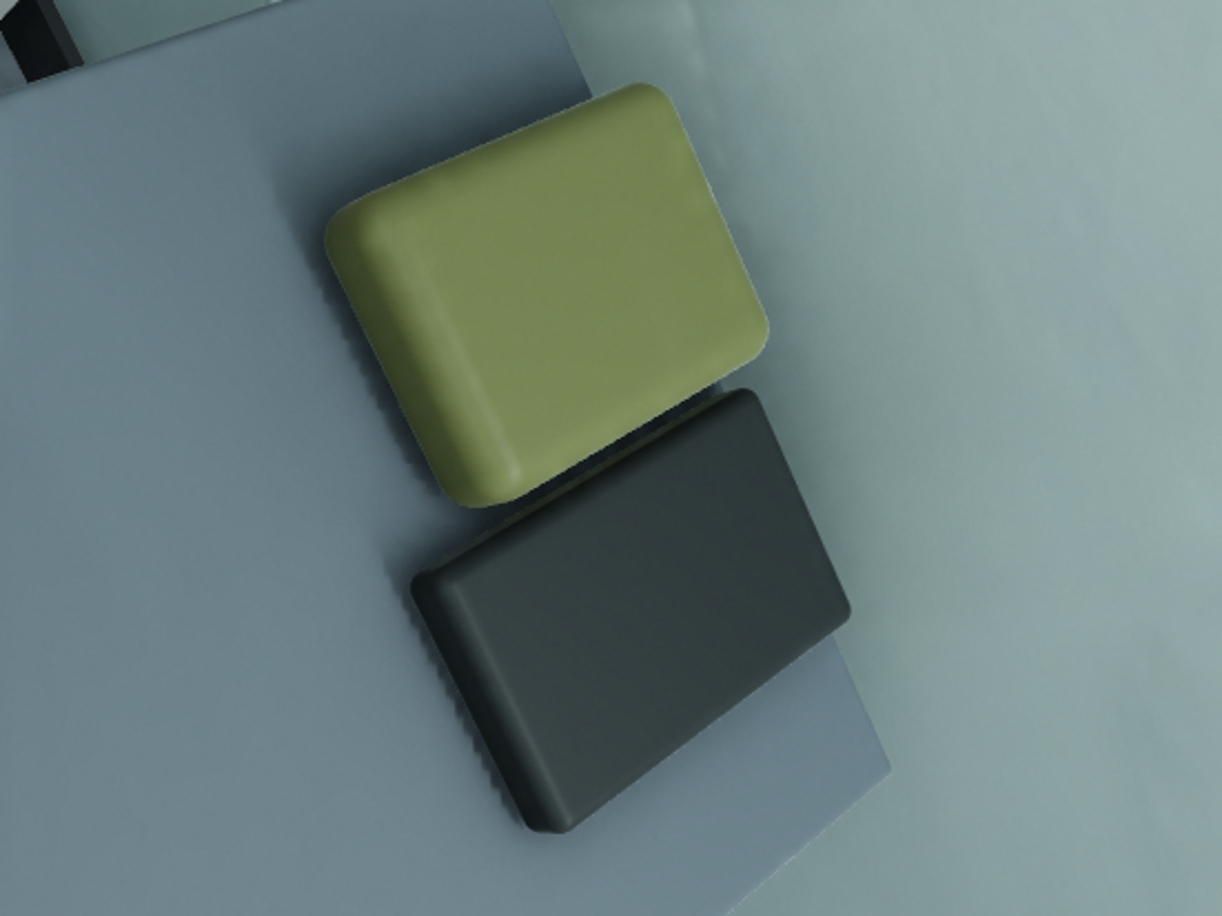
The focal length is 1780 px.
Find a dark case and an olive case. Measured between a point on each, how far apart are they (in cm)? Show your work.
Dark case: at (630, 564), depth ~ 74.0 cm
Olive case: at (506, 271), depth ~ 69.3 cm
Offset across the image ~ 12.4 cm
Depth offset = 74.0 - 69.3 = 4.7 cm
Distance = sqrt(offset across the image**2 + depth offset**2) = sqrt(12.4**2 + 4.7**2) = 13.3 cm
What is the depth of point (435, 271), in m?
0.673
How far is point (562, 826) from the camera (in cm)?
70.9
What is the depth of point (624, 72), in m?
0.929
